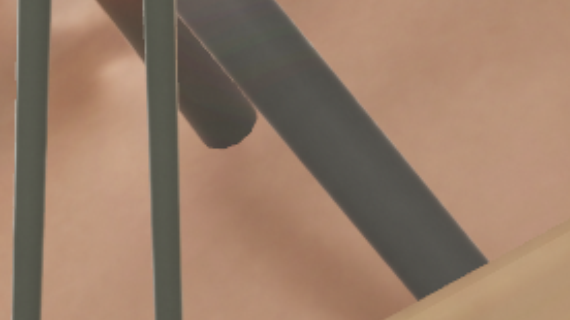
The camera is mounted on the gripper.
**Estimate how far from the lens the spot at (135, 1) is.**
About 58.3 centimetres.

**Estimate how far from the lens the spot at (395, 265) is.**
About 49.9 centimetres.

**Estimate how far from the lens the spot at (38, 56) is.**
About 7.5 centimetres.

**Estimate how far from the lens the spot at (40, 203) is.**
About 7.9 centimetres.

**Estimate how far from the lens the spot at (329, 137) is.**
About 48.3 centimetres.

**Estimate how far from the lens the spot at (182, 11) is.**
About 47.9 centimetres.

